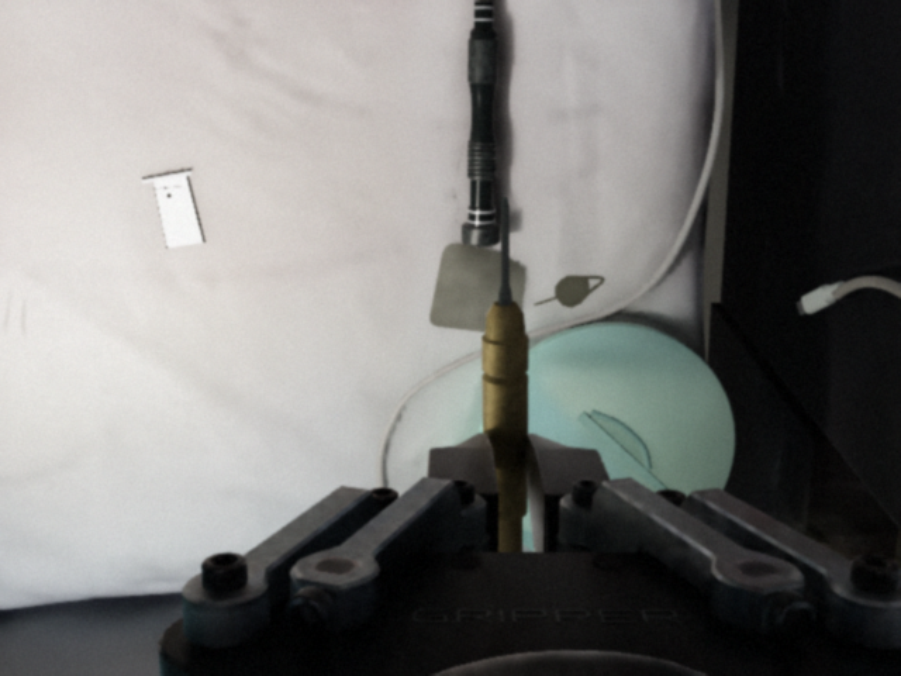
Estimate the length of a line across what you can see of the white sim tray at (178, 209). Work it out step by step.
Real span ≈ 3.3 cm
Edges: (167, 173), (180, 246)
Span in pixels = √((180 - 167)² + (246 - 173)²) = 74 px
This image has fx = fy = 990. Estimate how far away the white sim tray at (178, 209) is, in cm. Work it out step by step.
Distance from the camera = focal length × real span / span in pixels = 990 × 3.3 / 74 = 44.1 cm
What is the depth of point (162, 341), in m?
0.456
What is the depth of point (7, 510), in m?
0.488
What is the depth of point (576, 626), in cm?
12.1
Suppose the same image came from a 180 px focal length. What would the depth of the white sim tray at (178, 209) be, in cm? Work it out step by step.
Distance from the camera = focal length × real span / span in pixels = 180 × 3.3 / 74 = 8.0 cm
